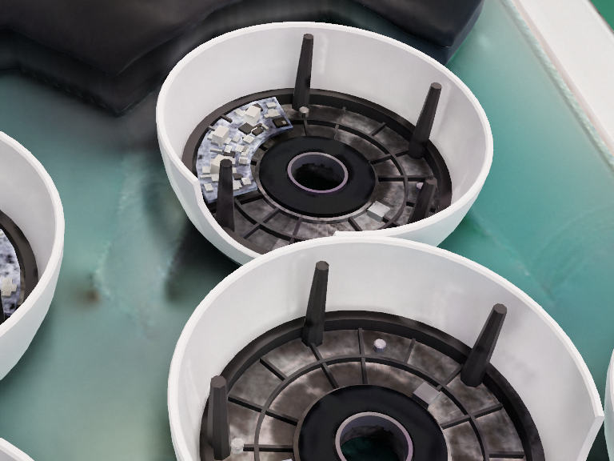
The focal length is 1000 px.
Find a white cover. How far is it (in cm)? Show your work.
Position in the image: (263, 166)
Opposite edges: (161, 154), (488, 121)
Size in pixels = √((488 − 161)² + (154 − 121)²) = 329 px
True size ≈ 12.1 cm
Depth = focal length × true size ÷ size in pixels = 1000 × 12.1 ÷ 329 = 36.8 cm
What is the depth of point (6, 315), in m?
0.311
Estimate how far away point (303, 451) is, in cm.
28.4
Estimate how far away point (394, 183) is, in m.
0.377
